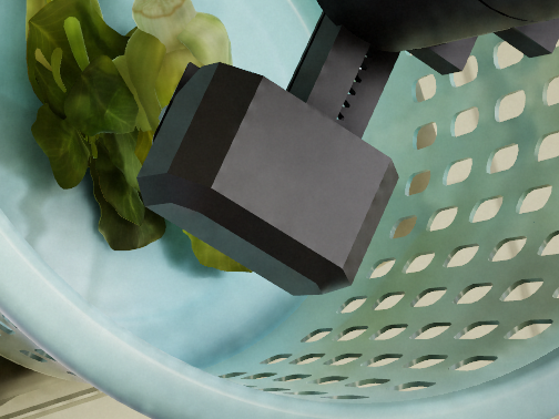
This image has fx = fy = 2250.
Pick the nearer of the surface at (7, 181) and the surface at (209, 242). surface at (209, 242)
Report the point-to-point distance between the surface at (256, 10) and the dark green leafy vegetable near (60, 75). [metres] 0.096
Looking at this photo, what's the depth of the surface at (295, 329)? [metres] 0.847
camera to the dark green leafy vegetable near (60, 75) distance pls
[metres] 0.845
